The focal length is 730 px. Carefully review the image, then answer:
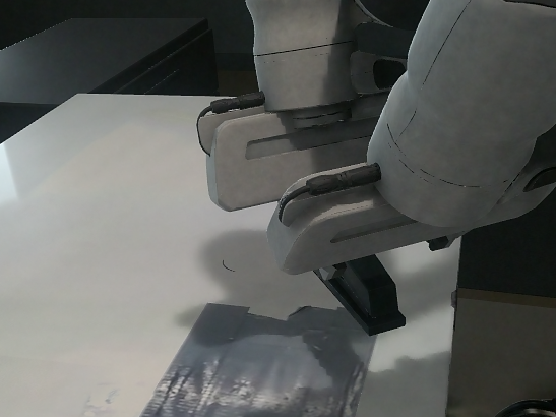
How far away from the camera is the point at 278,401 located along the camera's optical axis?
0.638 metres

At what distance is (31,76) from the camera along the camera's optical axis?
6.025 feet

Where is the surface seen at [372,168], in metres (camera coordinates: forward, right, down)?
(0.440, 0.057, -0.024)

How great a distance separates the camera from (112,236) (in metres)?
0.927

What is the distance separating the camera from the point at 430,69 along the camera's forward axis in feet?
1.191

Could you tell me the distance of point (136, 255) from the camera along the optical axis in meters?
0.880

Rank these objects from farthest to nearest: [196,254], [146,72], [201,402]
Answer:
1. [146,72]
2. [196,254]
3. [201,402]

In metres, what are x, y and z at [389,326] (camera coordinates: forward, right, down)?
(0.577, 0.088, 0.093)

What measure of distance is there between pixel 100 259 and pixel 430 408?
442 millimetres

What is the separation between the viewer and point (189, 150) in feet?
3.841

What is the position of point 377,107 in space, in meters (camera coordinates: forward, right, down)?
(0.620, 0.084, -0.086)

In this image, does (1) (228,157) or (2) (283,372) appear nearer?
(1) (228,157)

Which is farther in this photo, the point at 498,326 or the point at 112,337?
the point at 498,326

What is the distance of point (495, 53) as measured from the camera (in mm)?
329

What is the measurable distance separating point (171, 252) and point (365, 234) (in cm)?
44.6

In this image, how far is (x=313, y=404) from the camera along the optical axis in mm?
632

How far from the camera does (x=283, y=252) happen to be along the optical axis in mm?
475

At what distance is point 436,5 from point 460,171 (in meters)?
0.093

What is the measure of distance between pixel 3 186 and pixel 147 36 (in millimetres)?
1154

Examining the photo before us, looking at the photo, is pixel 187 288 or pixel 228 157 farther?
pixel 187 288

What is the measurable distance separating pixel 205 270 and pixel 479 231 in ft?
5.502

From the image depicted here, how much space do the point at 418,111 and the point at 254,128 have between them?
0.742 feet

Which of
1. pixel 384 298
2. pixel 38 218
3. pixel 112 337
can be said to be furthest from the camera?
pixel 38 218
